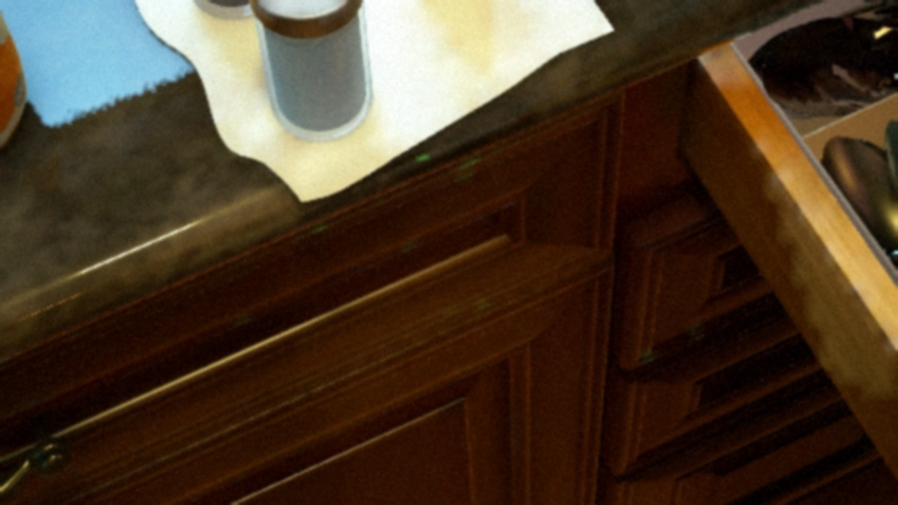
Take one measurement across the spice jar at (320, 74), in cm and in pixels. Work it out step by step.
Actual size ≈ 4.1 cm
Edges: (266, 81), (369, 68)
Size in the image = √((369 - 266)² + (81 - 68)²) = 104 px
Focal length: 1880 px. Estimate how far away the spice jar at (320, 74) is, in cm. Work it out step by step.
Distance from the camera = focal length · actual size / size in the image = 1880 · 4.1 / 104 = 74.1 cm
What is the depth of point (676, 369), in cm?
114.4
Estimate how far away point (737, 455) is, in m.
1.359
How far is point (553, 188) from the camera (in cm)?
88.5
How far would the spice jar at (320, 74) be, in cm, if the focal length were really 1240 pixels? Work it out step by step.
Distance from the camera = focal length · actual size / size in the image = 1240 · 4.1 / 104 = 48.9 cm
